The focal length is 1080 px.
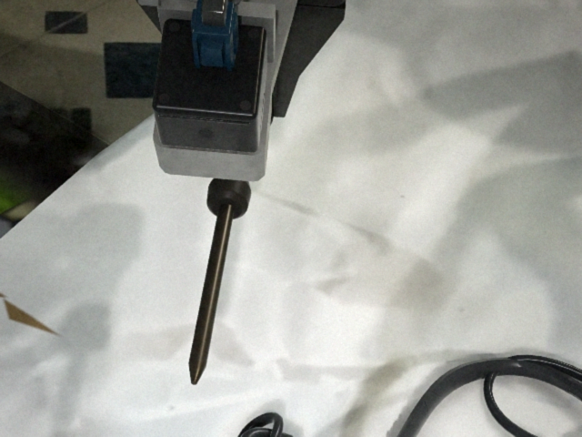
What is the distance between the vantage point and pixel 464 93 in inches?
23.01

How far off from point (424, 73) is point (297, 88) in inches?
2.89

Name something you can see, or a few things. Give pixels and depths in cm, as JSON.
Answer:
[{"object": "black handled screwdriver", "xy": [224, 194], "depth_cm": 39.0}]

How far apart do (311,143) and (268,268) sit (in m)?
0.09

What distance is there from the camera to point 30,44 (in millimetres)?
1403

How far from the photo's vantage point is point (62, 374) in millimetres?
419

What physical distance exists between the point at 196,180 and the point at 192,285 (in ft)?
0.23

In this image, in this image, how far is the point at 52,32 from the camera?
1.43 m

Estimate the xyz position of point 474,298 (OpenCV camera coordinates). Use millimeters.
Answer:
(79, 34, 466)

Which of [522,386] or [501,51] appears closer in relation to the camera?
[522,386]

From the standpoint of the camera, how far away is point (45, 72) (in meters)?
1.36

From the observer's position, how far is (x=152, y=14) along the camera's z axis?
37.0 centimetres

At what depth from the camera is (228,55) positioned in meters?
0.28

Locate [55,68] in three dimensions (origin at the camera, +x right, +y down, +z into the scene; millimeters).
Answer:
(-296, -189, 1364)

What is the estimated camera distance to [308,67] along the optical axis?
1.946 ft

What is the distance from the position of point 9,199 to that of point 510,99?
75.3cm

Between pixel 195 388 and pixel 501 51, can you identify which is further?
pixel 501 51
